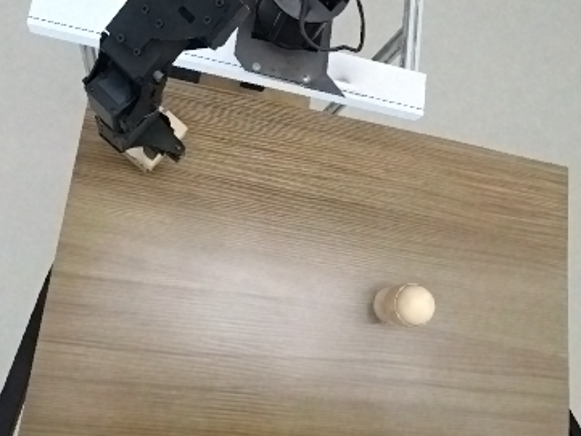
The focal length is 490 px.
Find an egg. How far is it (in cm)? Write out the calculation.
Position in the image: (417, 311)
Opposite edges: (415, 285), (415, 324)
Size in pixels = 324 - 285 = 39 px
True size ≈ 4.1 cm
Distance = focal length * true size / size in pixels = 490 * 4.1 / 39 = 51.5 cm
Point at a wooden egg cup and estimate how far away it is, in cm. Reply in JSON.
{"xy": [390, 308], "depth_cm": 53.4}
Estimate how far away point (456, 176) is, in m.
0.637
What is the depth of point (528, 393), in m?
0.608
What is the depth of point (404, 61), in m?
0.693
